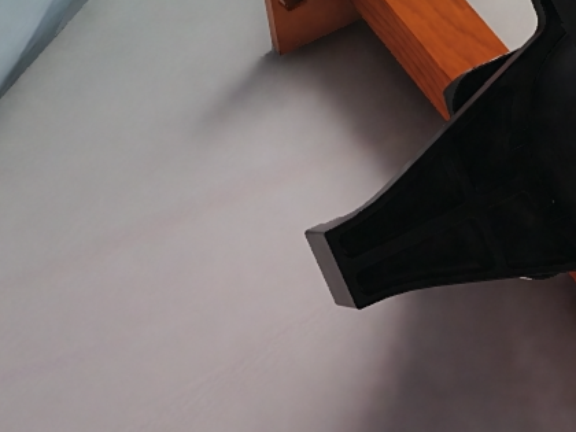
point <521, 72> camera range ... 467 millimeters.
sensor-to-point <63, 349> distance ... 553 millimeters.
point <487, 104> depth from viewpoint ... 469 millimeters.
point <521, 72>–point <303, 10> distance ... 150 millimeters.
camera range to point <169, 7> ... 635 millimeters.
